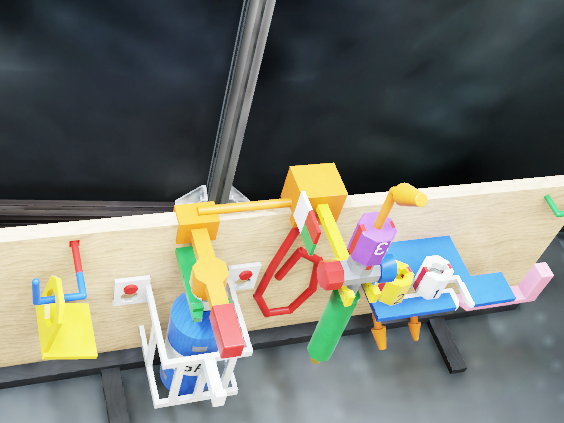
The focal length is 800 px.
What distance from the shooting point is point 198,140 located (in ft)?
2.40

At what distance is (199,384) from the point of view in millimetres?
612

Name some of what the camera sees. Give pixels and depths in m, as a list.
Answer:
- torch (329, 269): 0.527 m
- nozzle (375, 227): 0.504 m

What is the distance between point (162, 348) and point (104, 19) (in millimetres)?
256

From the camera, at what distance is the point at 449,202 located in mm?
651

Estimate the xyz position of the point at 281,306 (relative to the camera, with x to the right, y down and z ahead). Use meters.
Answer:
(-0.001, 0.084, 0.703)

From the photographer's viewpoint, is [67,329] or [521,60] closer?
[67,329]

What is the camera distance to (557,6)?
26.70 inches

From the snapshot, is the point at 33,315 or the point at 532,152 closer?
the point at 33,315

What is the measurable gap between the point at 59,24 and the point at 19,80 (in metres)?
0.07

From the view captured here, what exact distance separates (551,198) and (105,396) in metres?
0.41

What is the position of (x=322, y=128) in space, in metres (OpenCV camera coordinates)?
(0.038, -0.078, 0.746)

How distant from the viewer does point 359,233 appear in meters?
0.51

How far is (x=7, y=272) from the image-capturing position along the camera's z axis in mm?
555

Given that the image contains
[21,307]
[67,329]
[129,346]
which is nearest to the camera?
[67,329]

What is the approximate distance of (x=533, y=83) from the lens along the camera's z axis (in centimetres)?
74.5

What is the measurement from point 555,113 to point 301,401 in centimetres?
37.0

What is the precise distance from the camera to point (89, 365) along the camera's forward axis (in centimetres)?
66.5
